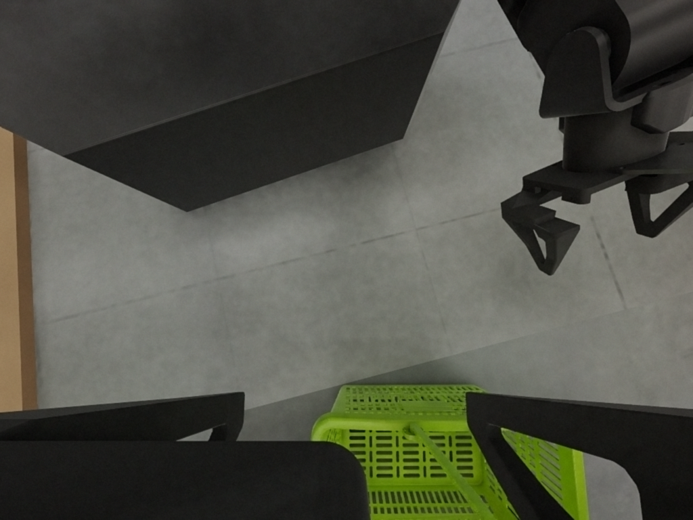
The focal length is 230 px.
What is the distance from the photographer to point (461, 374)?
0.471 m

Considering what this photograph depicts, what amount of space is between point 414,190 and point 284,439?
595 millimetres

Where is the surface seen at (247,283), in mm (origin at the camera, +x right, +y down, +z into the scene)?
(-216, 51, 492)

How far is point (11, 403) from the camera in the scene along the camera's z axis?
0.446 m

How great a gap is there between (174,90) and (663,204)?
3.128 feet

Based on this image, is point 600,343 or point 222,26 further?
point 600,343

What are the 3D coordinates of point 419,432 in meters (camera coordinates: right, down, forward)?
(0.087, 0.205, 0.269)

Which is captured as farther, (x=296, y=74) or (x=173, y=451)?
(x=296, y=74)

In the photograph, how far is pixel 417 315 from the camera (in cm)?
48.4

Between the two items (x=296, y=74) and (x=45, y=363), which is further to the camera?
(x=45, y=363)

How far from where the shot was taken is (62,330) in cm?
48.2

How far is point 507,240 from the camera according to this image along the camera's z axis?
50.1cm

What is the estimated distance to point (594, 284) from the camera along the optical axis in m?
0.490

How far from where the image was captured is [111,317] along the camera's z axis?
1.590ft

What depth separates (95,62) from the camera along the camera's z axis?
275mm

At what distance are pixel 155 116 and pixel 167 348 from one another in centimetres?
44.1

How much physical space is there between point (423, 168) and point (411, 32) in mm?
268

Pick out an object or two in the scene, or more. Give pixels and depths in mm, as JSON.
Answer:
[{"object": "green basket", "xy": [332, 429], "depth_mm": 366}]
